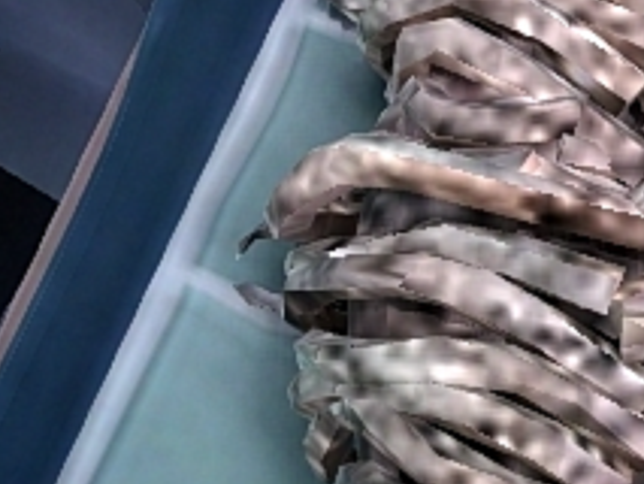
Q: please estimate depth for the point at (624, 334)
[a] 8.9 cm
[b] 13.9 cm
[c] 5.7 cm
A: [b] 13.9 cm
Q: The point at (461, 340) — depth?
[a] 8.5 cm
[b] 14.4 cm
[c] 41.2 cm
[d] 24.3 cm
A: [b] 14.4 cm
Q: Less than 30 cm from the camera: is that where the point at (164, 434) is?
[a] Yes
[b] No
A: [a] Yes
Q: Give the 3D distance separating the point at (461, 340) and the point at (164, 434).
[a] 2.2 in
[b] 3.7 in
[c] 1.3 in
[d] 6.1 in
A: [a] 2.2 in
